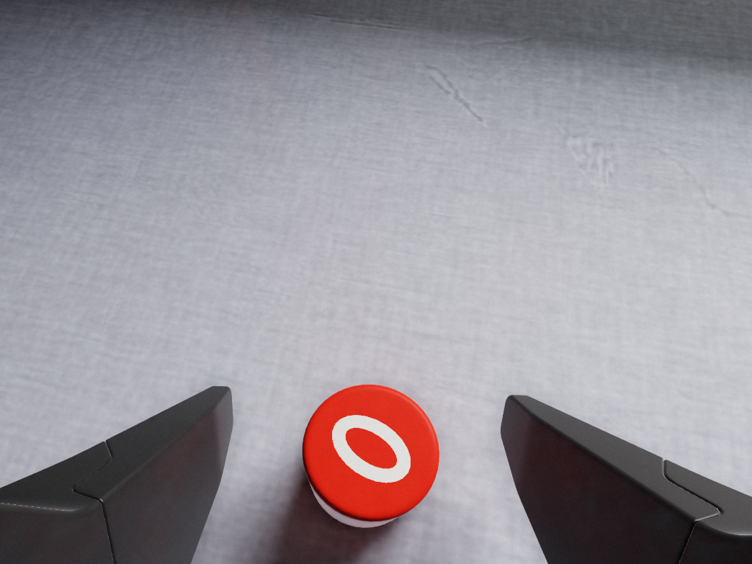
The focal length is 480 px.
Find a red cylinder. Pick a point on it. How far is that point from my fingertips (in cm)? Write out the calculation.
Where the fingertips would meet: at (366, 412), depth ≈ 11.0 cm
Red cylinder: at (350, 442), depth ≈ 9.9 cm
Forward = object depth - fingertip depth = 9.9 - 11.0 = -1.1 cm
Right of the fingertips ≈ -0.4 cm
Down from the fingertips ≈ 0.5 cm
Straight-line distance = √(forward² + right² + down²) = √((-1.1)² + (-0.4)² + 0.5²) = 1.3 cm
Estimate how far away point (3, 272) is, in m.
0.15
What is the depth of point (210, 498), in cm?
9.6
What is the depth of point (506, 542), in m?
0.12
